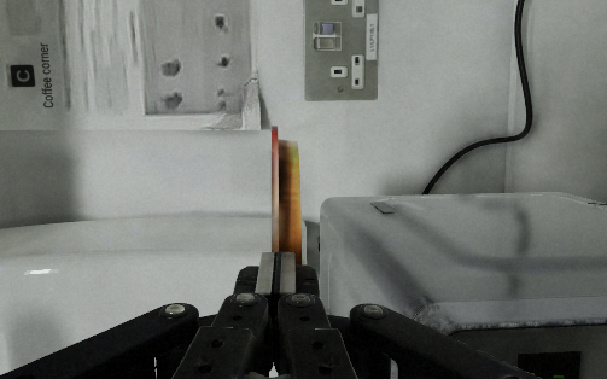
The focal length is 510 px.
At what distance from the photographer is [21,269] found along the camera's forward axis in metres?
0.461

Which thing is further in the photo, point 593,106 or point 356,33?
point 356,33

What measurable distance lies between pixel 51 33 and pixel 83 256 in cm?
25.5

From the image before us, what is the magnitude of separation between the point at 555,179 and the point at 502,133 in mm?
104

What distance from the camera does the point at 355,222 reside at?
1.176 ft

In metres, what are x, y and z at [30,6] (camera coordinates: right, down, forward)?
(-0.295, -0.198, 0.539)

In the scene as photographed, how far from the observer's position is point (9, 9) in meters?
0.537

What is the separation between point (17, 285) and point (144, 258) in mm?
115

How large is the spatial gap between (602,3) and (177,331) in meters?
0.491

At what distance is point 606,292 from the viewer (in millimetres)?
220

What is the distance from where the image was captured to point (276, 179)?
0.613ft

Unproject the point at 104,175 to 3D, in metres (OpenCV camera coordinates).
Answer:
(-0.228, -0.016, 0.579)

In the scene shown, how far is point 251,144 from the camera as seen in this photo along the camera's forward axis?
1.941 ft

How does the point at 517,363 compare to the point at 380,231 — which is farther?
the point at 380,231

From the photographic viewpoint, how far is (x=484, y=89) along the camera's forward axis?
61.1 centimetres

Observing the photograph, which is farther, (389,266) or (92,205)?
(92,205)

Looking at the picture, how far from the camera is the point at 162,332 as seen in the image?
0.395ft

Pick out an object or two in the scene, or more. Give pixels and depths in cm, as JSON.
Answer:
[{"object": "instruction sheet", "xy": [91, 51], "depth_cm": 55.4}]
